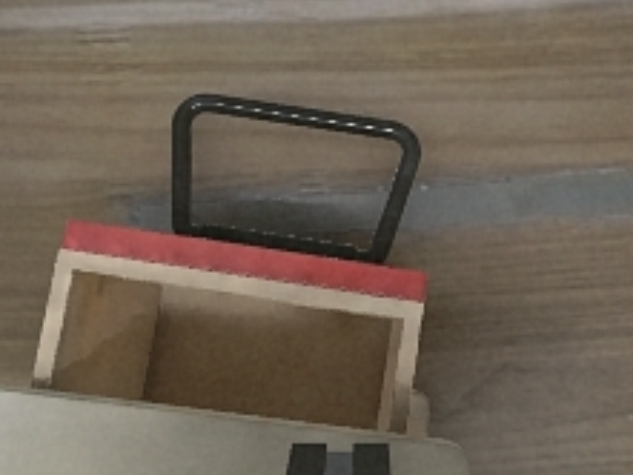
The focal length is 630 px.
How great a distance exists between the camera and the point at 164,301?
0.929 feet

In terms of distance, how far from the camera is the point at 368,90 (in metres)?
0.300

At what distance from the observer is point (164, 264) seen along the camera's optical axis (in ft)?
0.649

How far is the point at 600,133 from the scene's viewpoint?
288 mm

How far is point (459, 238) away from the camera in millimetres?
288

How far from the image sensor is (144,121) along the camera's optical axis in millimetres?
307

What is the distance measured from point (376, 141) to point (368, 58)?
41 mm

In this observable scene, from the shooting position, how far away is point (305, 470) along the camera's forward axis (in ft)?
0.373

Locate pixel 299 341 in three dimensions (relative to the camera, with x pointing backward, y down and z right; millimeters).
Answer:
(-276, 46, -6)

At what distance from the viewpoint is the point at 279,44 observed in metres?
0.306

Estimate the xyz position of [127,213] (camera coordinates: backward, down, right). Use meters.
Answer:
(-0.303, -0.011, -0.085)

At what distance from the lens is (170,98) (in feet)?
1.009

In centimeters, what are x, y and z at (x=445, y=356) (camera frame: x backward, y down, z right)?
(-28.3, 5.4, 6.0)
